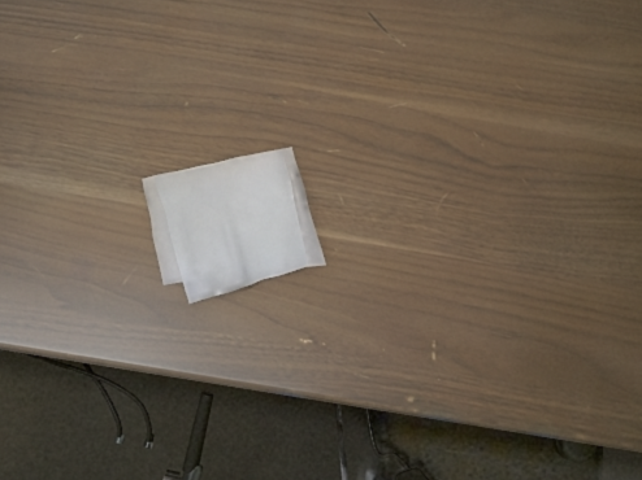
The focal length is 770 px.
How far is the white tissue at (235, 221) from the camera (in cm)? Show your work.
Actual span ≈ 10.8 cm
Endpoints: (154, 244), (307, 202)
Span in the image = √((307 − 154)² + (244 − 202)²) = 159 px
Depth = focal length × actual span / span in the image = 770 × 10.8 / 159 = 52.3 cm
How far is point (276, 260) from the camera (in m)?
0.515
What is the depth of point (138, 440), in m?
1.313
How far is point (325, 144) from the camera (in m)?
0.543
